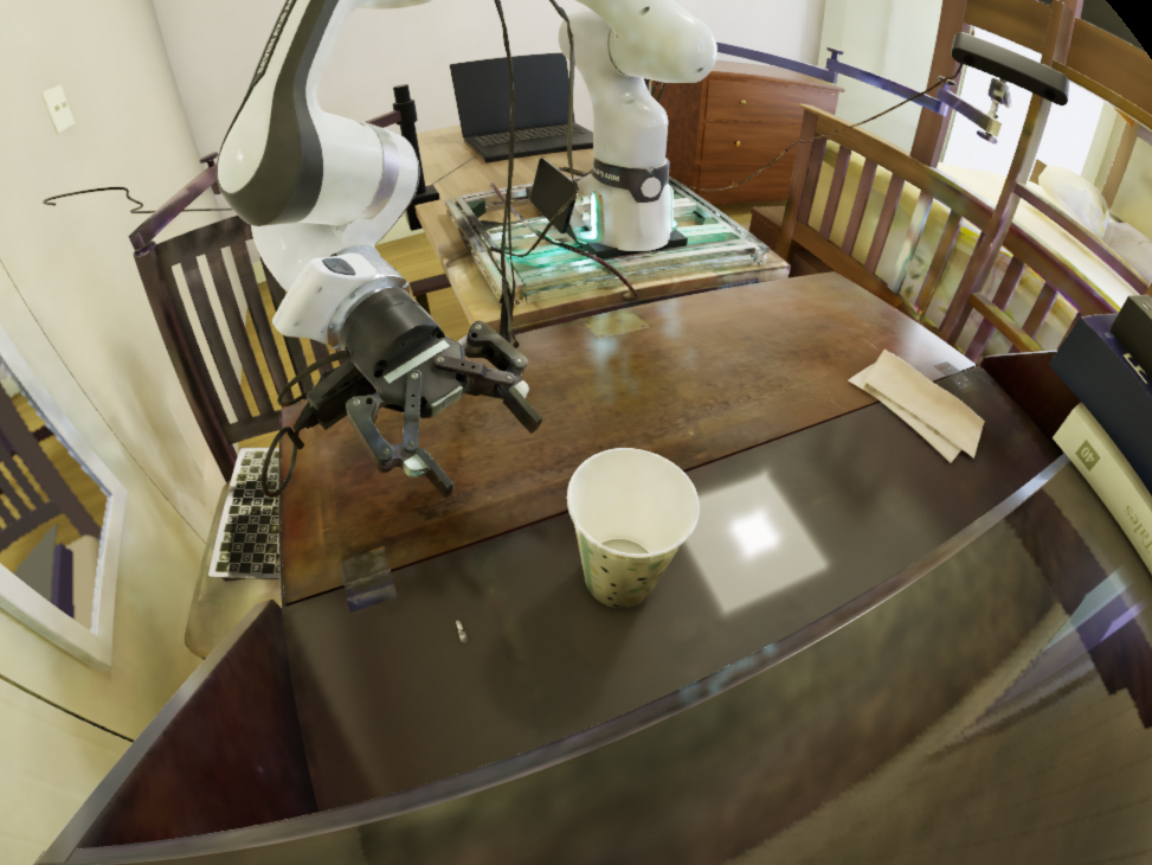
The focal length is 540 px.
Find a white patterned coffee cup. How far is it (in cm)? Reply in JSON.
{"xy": [648, 520], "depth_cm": 41.5}
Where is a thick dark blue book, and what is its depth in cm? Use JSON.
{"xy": [1099, 378], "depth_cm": 13.9}
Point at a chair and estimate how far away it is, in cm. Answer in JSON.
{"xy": [177, 331], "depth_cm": 78.9}
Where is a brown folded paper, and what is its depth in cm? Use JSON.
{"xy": [961, 425], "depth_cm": 49.5}
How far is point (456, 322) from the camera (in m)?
2.033
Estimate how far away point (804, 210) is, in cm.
134.1
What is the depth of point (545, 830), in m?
0.115
